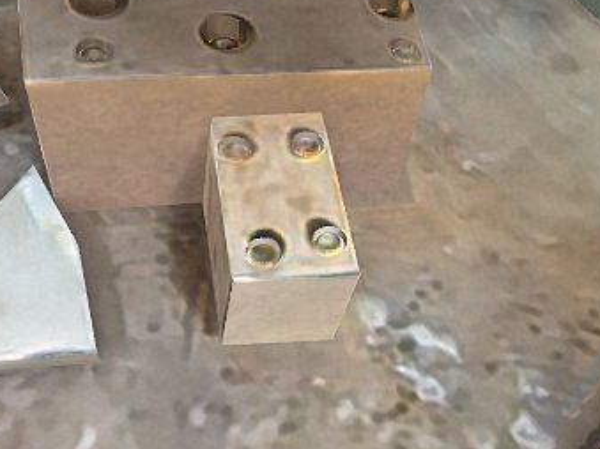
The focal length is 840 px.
I want to know how far the white scrap at <25, 310> is from the camera. Use meters. Answer in JSON.
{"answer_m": 0.334}

i need the depth for the small wooden block at <278, 251>
Use meters. Answer in JSON.
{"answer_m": 0.314}

The small wooden block at <278, 251> is how far from the white scrap at <25, 310> in meters? Answer in JSON.
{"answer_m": 0.102}

The spot at <330, 186> is how far from the camera in meters? Answer in JSON.
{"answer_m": 0.327}

Is the spot at <236, 281> or is the spot at <55, 250> the farther one from the camera? Answer in JSON.
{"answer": "spot at <55, 250>"}

what depth is the spot at <45, 303> at
Use meters. Answer in JSON.
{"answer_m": 0.337}

Estimate the distance that separates the spot at <55, 250> and the spot at <330, 186>. Use meters. Answer in JSON.
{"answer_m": 0.115}

